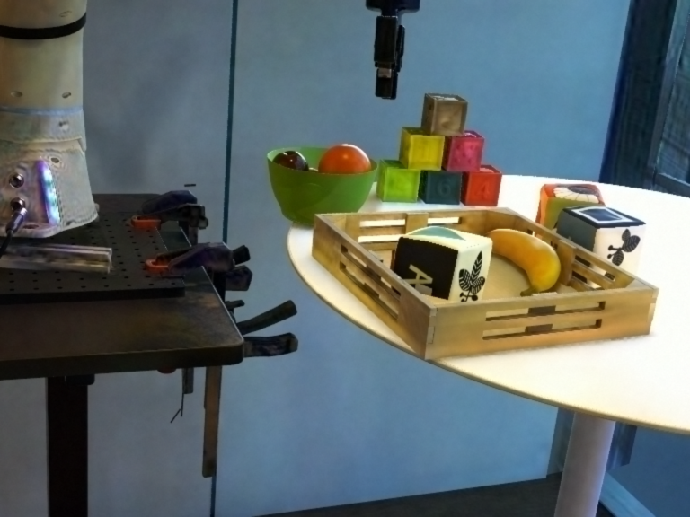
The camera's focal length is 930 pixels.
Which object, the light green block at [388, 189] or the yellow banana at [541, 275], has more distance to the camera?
light green block

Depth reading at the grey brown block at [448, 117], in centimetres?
138.8

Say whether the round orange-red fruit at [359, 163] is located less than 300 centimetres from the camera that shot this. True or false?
True

